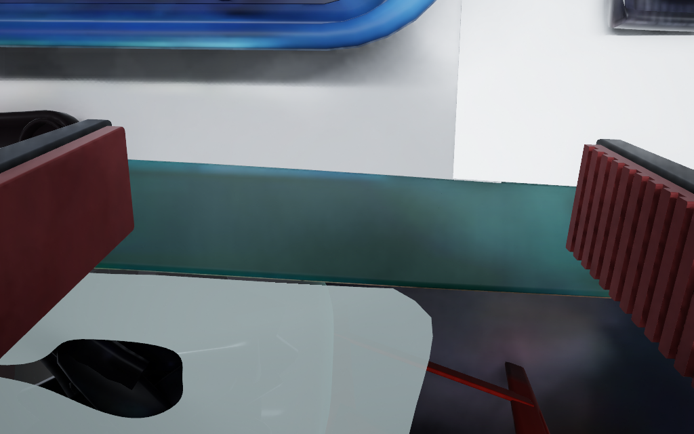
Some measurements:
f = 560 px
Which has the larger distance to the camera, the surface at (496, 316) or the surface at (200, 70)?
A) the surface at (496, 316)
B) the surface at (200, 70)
A)
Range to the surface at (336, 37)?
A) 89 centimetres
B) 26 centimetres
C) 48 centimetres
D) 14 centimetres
D)
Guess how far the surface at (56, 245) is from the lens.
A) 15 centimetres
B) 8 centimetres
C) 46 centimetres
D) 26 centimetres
B)
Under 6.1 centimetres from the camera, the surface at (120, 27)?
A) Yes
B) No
B)
